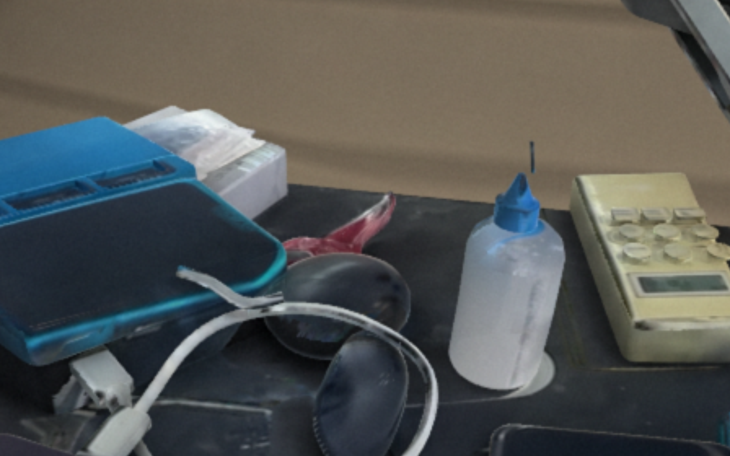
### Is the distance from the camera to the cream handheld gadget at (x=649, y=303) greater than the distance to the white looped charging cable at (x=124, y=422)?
yes

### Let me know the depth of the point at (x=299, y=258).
~505 mm

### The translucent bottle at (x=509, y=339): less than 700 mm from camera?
yes

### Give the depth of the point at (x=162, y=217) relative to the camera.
~489 mm

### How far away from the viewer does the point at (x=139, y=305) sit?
~448 mm

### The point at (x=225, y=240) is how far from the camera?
~480 mm

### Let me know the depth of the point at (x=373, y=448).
~424 mm

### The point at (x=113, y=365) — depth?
~440 mm

